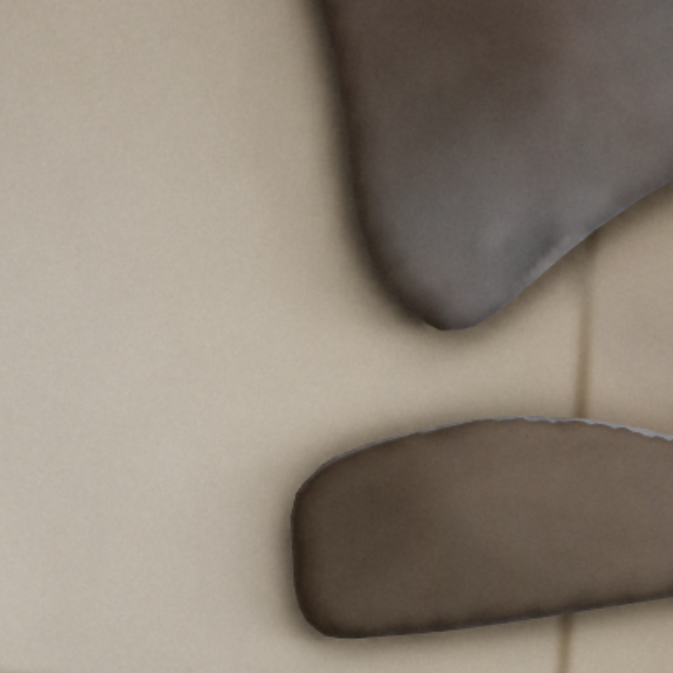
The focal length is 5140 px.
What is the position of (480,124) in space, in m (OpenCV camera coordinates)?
(0.033, -0.049, 1.178)

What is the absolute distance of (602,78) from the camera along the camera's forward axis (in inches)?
46.21

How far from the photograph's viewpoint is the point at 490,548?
1.161 meters

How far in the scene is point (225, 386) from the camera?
3.885 feet

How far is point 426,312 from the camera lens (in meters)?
1.178

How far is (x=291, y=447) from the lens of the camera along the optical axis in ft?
3.873

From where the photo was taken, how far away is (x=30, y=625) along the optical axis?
46.14 inches

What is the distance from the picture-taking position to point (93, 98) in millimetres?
1202

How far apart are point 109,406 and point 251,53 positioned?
91mm

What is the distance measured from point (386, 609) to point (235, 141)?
0.119 m

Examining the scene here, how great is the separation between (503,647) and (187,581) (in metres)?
0.074

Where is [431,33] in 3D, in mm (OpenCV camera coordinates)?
(22, -70, 1184)

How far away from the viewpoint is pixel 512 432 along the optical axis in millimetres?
1169

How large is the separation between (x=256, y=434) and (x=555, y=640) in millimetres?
84

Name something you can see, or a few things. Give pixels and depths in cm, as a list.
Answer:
- grey-brown slab (530, 2): 117.7 cm
